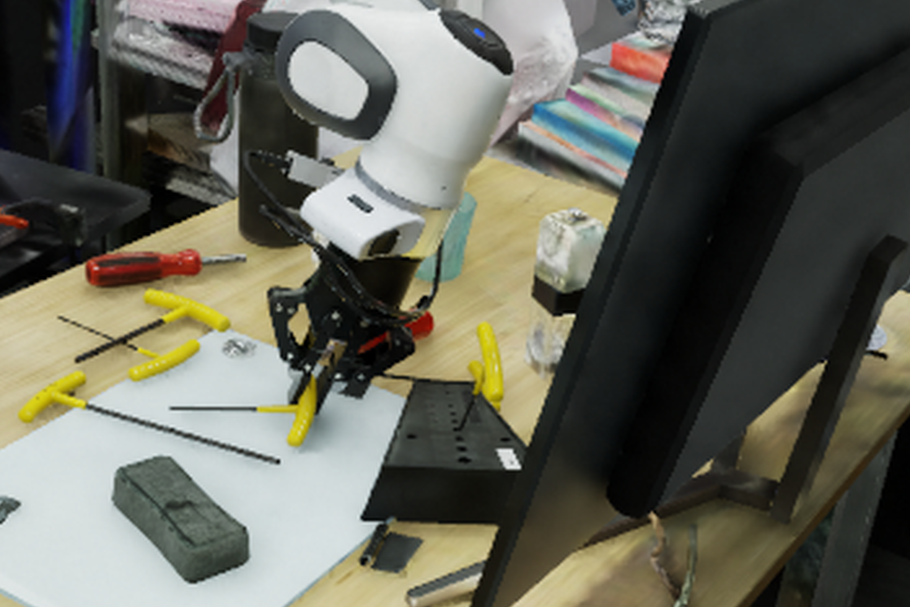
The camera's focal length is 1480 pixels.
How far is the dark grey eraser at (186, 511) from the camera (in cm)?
111.0
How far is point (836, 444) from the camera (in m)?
1.319
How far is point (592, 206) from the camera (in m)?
1.743
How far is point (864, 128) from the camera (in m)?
0.902
